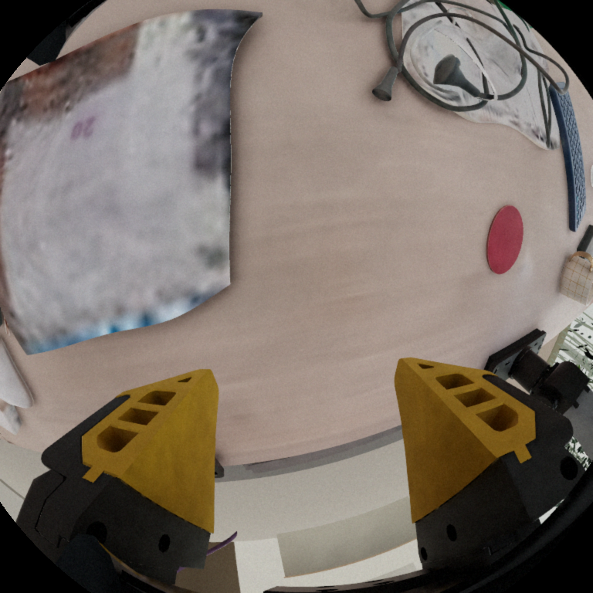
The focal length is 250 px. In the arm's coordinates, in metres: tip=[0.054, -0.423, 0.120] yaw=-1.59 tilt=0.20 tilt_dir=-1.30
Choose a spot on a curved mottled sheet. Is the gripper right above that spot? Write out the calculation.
Curved mottled sheet: pixel (160, 99)
Going straight down, the gripper lands at: (273, 277)
Error right in the picture ≈ -0.065 m
Error up in the picture ≈ 0.141 m
Picture right, in the arm's axes = (cos(yaw), sin(yaw)) = (cos(-1.59), sin(-1.59)) = (-0.019, -1.000)
Picture up, in the arm's axes = (-sin(yaw), cos(yaw)) = (1.000, -0.019)
Move = error right * picture right + error up * picture up = -0.065 * (-0.019, -1.000) + 0.141 * (1.000, -0.019) = (0.142, 0.062) m
New position = tip + move = (0.054, -0.423) + (0.142, 0.062) = (0.196, -0.361) m
Length of the move = sqrt(0.142^2 + 0.062^2) = 0.155 m
Lined up (within 0.02 m)? 0.155 >= 0.02, so no
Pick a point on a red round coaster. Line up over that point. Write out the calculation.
Red round coaster: pixel (498, 254)
Going straight down, the gripper lands at: (273, 277)
Error right in the picture ≈ 0.261 m
Error up in the picture ≈ 0.001 m
Picture right, in the arm's axes = (cos(yaw), sin(yaw)) = (cos(-1.59), sin(-1.59)) = (-0.019, -1.000)
Picture up, in the arm's axes = (-sin(yaw), cos(yaw)) = (1.000, -0.019)
Move = error right * picture right + error up * picture up = 0.261 * (-0.019, -1.000) + 0.001 * (1.000, -0.019) = (-0.004, -0.261) m
New position = tip + move = (0.054, -0.423) + (-0.004, -0.261) = (0.050, -0.684) m
Length of the move = sqrt((-0.004)^2 + (-0.261)^2) = 0.261 m
Lined up to begin with (within 0.02 m)? 0.261 >= 0.02, so no
